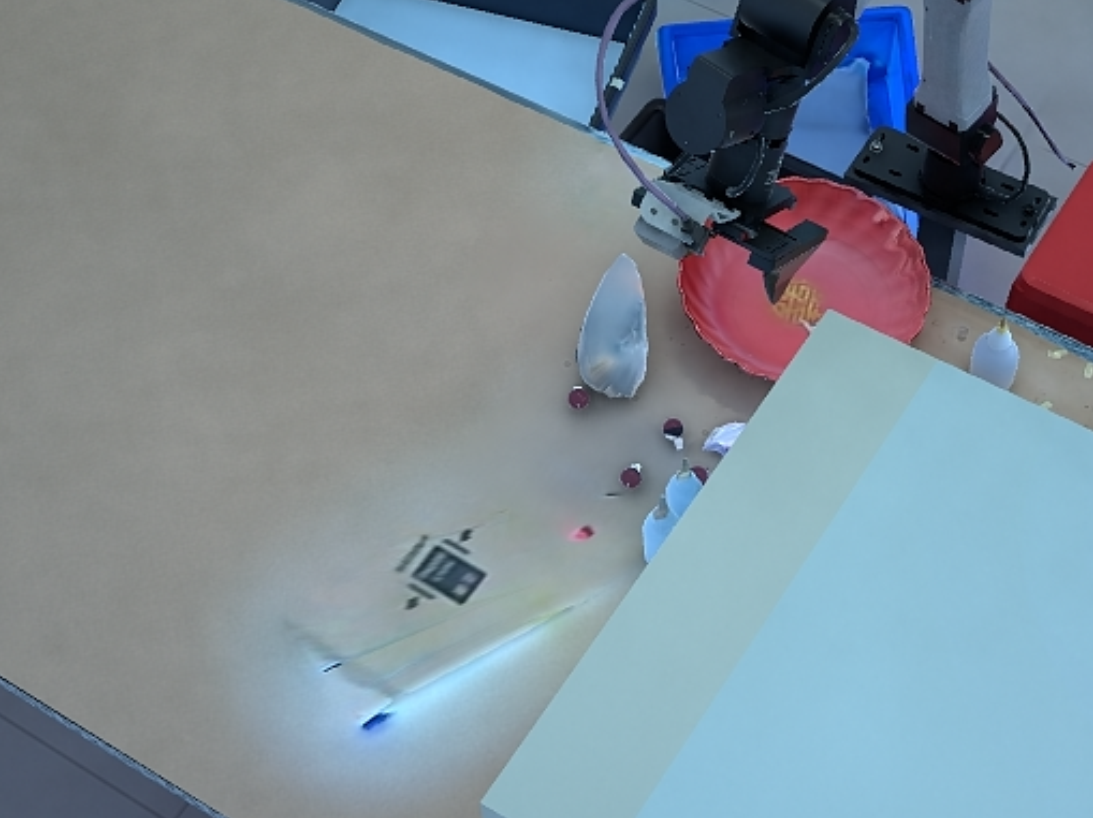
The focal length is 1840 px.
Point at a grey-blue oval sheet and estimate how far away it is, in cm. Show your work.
Pixel: (623, 325)
Edges: (607, 394), (621, 255)
Apparent size = √((621 − 607)² + (394 − 255)²) = 140 px
Actual size ≈ 14.2 cm
Distance = focal length × actual size / apparent size = 1840 × 14.2 / 140 = 186.6 cm
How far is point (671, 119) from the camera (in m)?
1.41
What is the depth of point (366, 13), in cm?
243.7
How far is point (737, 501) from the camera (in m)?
1.42
